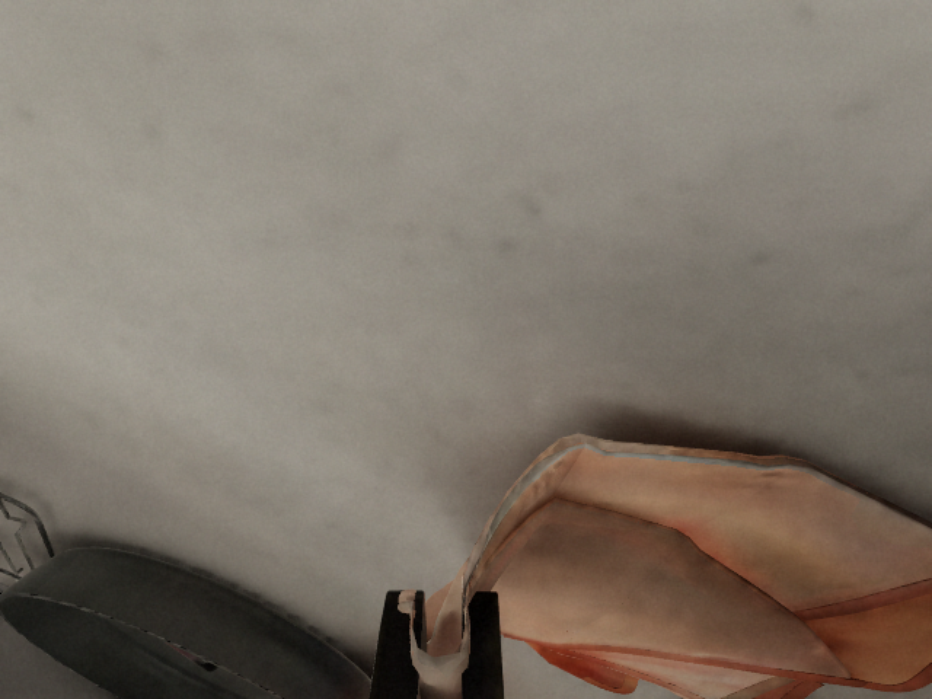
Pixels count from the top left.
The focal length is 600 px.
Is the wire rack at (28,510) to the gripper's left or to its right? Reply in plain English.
In this image, the wire rack at (28,510) sits on the gripper's left.
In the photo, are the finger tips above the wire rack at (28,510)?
No.
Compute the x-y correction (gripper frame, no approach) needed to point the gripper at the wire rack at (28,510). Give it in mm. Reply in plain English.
To line the gripper up with the wire rack at (28,510) in its own frame, it should move 215 mm to the left and 117 mm down.
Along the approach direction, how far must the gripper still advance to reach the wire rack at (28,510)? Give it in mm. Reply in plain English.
The fingertips would draw level with the wire rack at (28,510) after a forward move of 152 mm.
